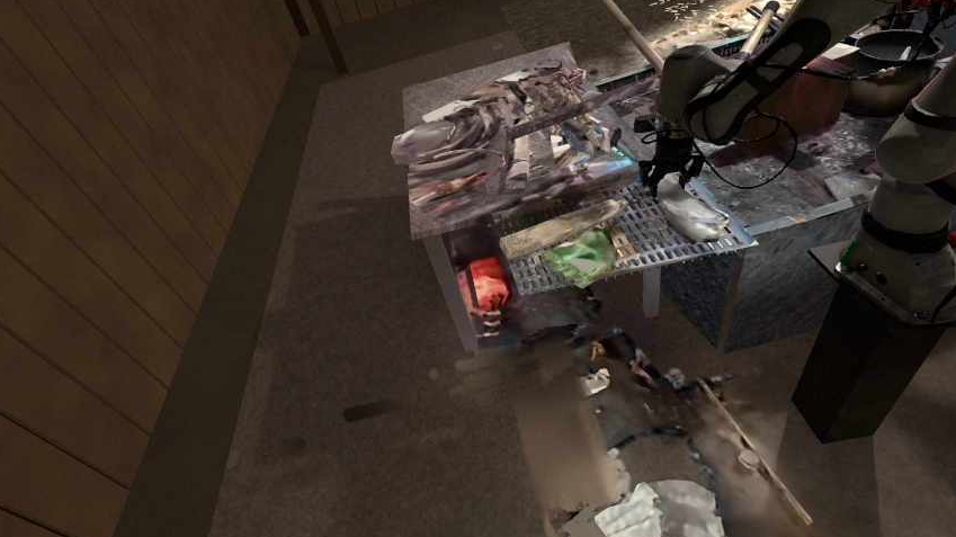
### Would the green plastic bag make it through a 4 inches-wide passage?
Nope.

